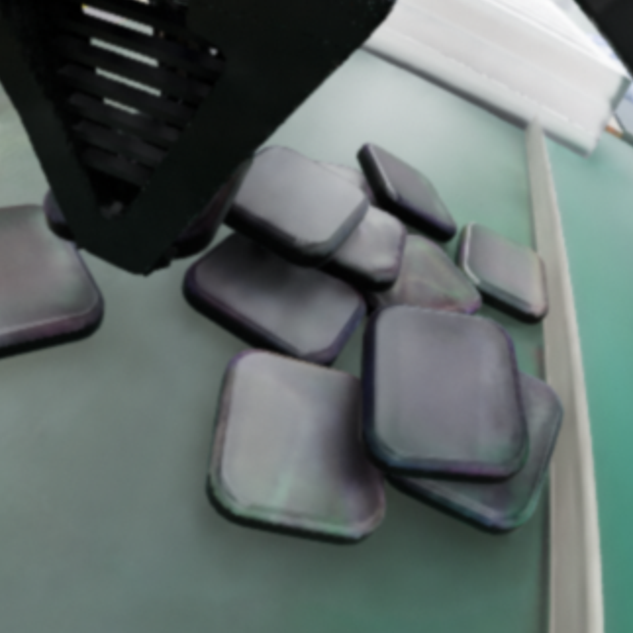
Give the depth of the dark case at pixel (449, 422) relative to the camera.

130 mm

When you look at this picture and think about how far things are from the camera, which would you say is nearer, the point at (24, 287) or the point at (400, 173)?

the point at (24, 287)

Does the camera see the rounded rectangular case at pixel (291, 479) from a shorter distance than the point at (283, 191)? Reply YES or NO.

YES

